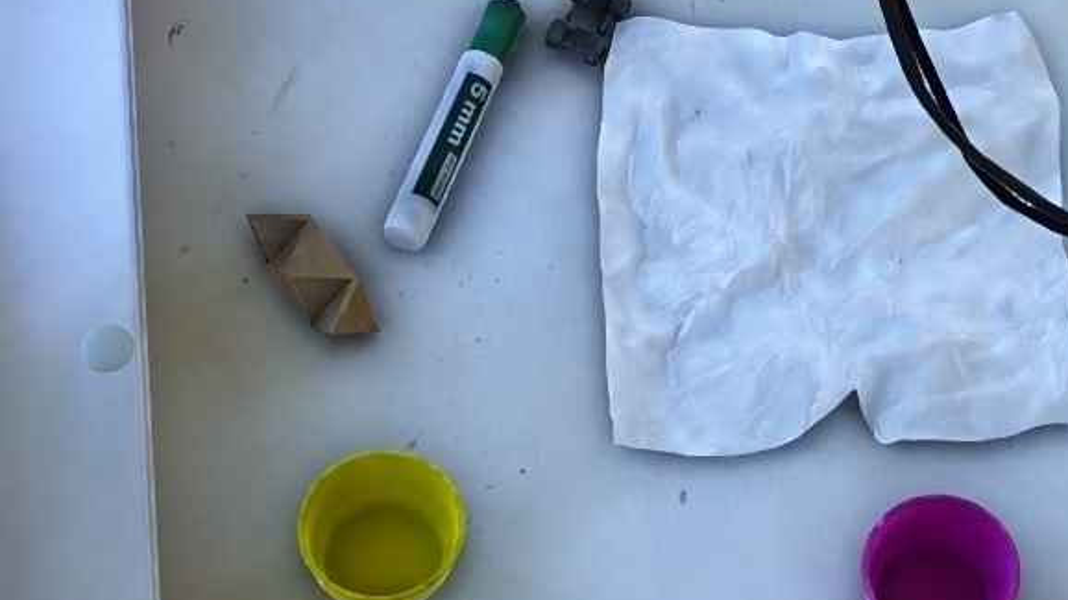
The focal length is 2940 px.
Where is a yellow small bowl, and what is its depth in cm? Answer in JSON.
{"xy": [392, 521], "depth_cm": 111.7}
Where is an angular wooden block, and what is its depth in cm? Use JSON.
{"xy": [287, 250], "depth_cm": 116.2}
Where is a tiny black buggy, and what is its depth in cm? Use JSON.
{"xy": [594, 17], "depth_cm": 124.3}
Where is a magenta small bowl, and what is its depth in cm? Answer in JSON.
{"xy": [956, 571], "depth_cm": 113.7}
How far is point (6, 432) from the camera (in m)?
1.041
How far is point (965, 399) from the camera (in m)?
1.168
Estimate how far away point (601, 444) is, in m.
1.150
